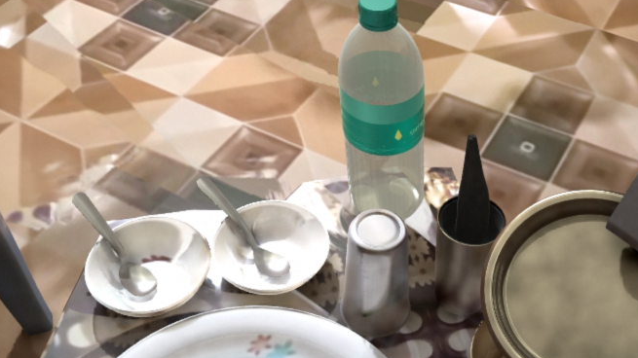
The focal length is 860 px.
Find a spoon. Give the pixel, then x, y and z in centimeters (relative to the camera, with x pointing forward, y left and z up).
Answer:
(136, 275), at (83.3, 17.3, -9.2)

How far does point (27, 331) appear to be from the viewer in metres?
1.290

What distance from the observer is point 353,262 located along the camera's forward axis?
0.736 metres

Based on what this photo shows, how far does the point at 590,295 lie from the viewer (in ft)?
1.972

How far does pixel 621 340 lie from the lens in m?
0.582

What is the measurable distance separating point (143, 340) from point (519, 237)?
335mm

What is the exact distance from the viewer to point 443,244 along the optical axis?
0.738m

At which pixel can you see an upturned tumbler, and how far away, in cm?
[384,304], 75.9 cm

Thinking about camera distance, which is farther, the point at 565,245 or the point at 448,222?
the point at 448,222

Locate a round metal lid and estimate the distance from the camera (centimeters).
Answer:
(611, 340), 58.4 centimeters

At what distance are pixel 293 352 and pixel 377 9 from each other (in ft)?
1.005

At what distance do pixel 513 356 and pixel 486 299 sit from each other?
4.5 centimetres

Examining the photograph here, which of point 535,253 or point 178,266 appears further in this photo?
point 178,266

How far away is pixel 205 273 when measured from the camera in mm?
798

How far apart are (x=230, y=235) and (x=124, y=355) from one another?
162 millimetres

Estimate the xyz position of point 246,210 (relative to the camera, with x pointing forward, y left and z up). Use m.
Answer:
(0.858, 0.071, -0.031)

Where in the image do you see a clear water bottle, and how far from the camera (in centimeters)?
(381,145), 79.4 centimeters

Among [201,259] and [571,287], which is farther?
[201,259]

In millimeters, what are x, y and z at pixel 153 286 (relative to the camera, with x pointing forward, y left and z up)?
(827, 156, -102)

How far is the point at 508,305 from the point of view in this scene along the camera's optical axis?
2.024 feet

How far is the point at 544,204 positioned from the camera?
63.0 centimetres
